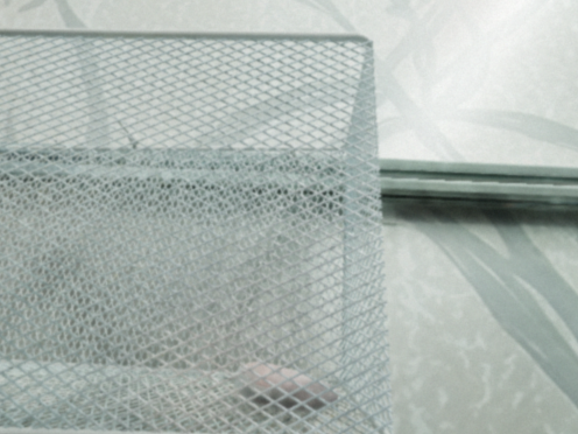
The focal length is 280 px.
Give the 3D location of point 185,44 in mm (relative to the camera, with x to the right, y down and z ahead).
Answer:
(-50, -84, 141)

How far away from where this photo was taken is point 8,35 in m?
0.15

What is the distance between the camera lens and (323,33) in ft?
0.45

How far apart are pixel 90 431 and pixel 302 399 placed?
0.08m

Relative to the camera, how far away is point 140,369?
0.628ft

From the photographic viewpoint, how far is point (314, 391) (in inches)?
4.40

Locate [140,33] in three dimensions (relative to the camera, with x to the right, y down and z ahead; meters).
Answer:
(-0.072, -0.090, 0.143)

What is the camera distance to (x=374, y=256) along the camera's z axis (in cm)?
12.0

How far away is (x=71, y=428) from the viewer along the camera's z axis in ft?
0.33

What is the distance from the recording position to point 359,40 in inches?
5.42

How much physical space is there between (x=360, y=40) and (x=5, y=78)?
6.73 inches

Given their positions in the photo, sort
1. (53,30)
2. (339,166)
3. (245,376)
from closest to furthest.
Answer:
(245,376)
(53,30)
(339,166)

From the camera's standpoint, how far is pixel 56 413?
9.8 centimetres

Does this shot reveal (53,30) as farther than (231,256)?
Yes

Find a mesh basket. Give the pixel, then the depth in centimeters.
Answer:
(249, 35), 14.0 centimeters

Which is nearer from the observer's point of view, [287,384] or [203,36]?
[287,384]

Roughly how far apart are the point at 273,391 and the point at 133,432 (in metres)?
0.05
